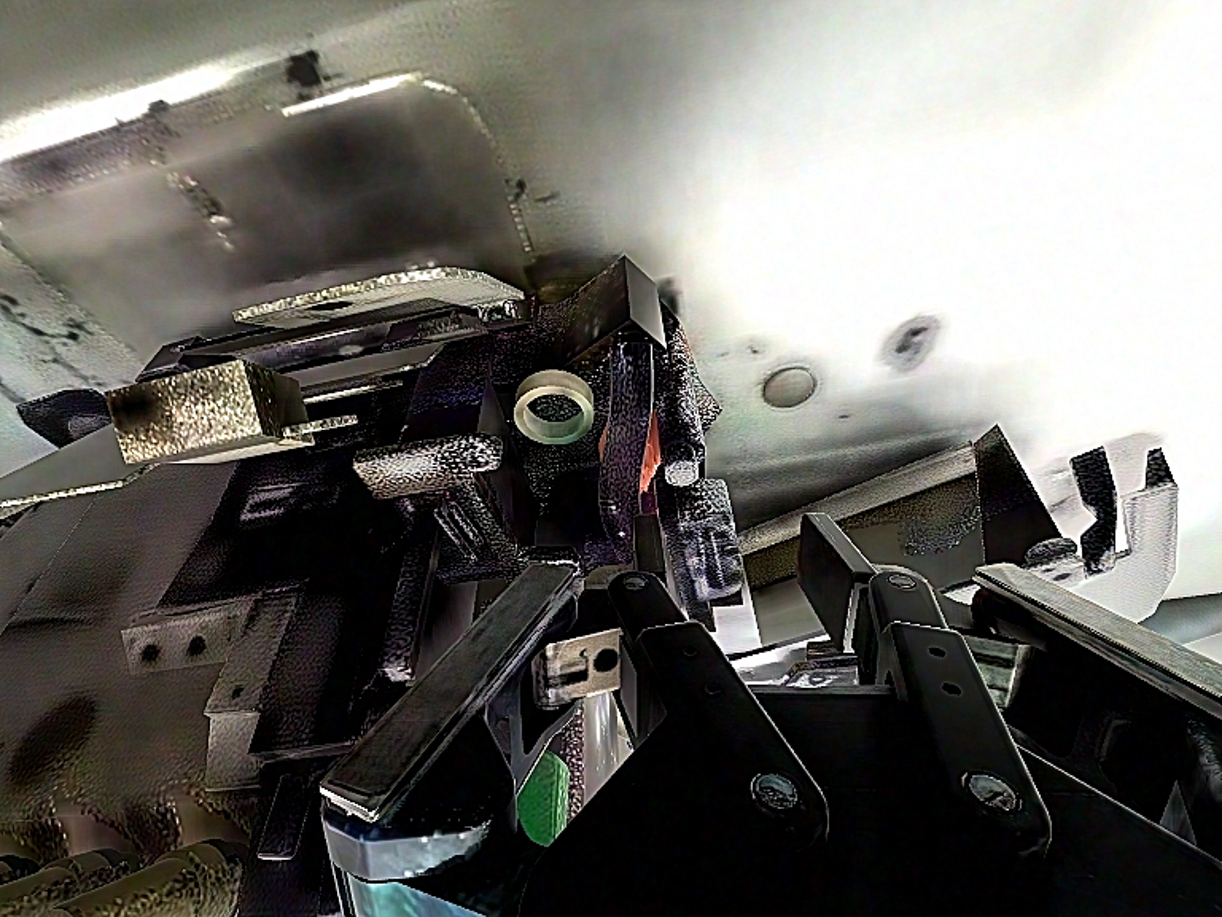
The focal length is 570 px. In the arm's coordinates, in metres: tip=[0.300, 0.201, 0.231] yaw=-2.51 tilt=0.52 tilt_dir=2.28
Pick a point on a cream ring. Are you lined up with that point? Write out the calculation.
Cream ring: pixel (573, 427)
Spot straight below the gripper: (675, 290)
Error right in the picture ≈ -0.048 m
Error up in the picture ≈ -0.030 m
Picture right, in the arm's axes = (cos(yaw), sin(yaw)) = (cos(-2.51), sin(-2.51)) = (-0.807, -0.590)
Picture up, in the arm's axes = (-sin(yaw), cos(yaw)) = (0.590, -0.807)
Move = error right * picture right + error up * picture up = -0.048 * (-0.807, -0.590) + (-0.030) * (0.590, -0.807) = (0.021, 0.053) m
Target = tip + move = (0.300, 0.201) + (0.021, 0.053) = (0.321, 0.254) m
Length of the move = sqrt(0.021^2 + 0.053^2) = 0.057 m
Lined up (within 0.02 m)? 0.057 >= 0.02, so no
